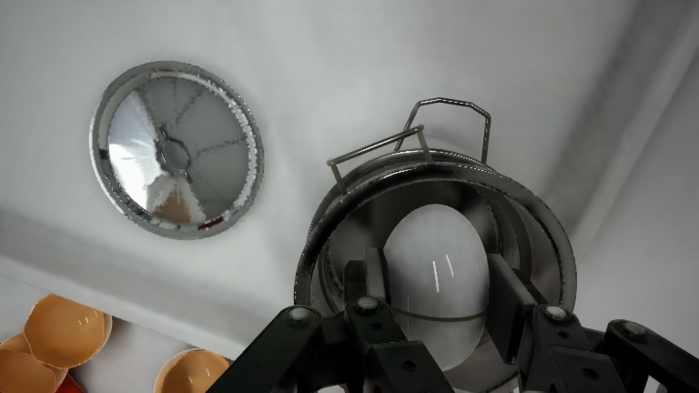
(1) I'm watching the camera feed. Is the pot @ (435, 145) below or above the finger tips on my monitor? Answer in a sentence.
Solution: In the photo, the pot @ (435, 145) is above the finger tips.
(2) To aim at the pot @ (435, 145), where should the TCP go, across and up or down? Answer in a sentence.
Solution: Lining the jaws up with the pot @ (435, 145) requires a translation of 0.9 centimeters right and 3.9 centimeters up.
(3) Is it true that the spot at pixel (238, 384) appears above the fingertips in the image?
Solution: No.
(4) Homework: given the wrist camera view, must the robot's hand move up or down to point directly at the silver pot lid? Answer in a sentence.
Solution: In the gripper's camera frame, the direction toward the silver pot lid is up.
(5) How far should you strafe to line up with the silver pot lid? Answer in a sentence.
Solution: The arm's lateral step to align the jaws with the silver pot lid is 13.4 centimeters left.
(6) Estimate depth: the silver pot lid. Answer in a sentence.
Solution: Seen from the camera, the silver pot lid lies at a depth of 24.7 centimeters.
